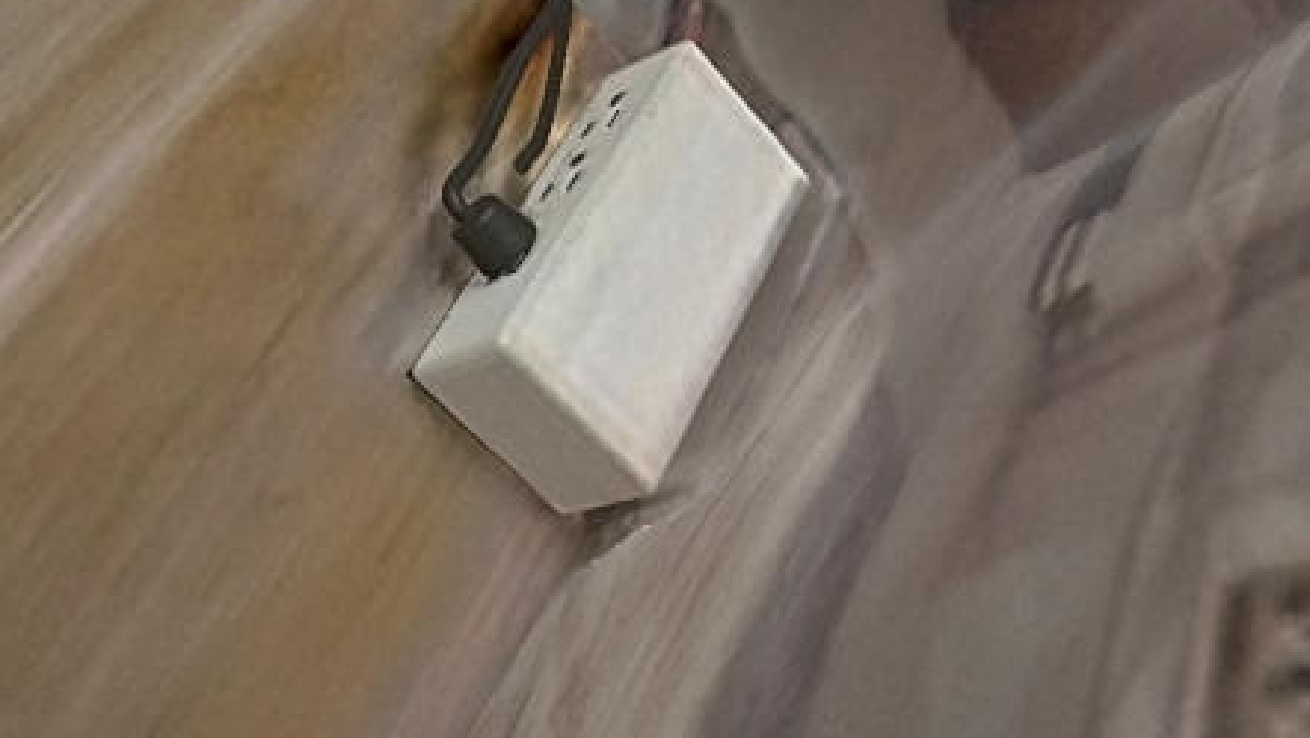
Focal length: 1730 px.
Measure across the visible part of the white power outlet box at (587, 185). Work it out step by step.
Real span ~ 10.6 cm
Edge pixels: (468, 150), (779, 242)
Span in the image = sqrt((779 - 468)**2 + (242 - 150)**2) = 324 px
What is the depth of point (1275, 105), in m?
0.40
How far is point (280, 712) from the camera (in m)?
0.45
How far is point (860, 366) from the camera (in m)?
0.48
